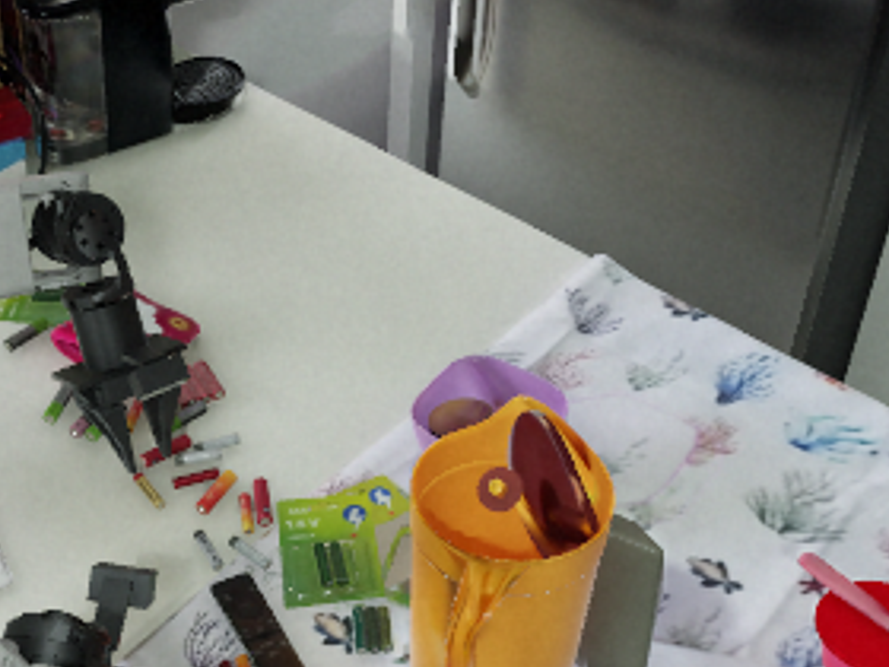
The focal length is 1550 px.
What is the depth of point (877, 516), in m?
1.41
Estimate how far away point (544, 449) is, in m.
1.11
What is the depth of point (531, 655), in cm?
112.1
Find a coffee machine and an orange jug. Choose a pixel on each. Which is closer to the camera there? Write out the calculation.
Coffee machine: pixel (128, 4), depth: about 170.5 cm
Orange jug: pixel (512, 471), depth: about 109.0 cm
Compare the depths: 109.0 < 170.5
Closer to the camera: orange jug
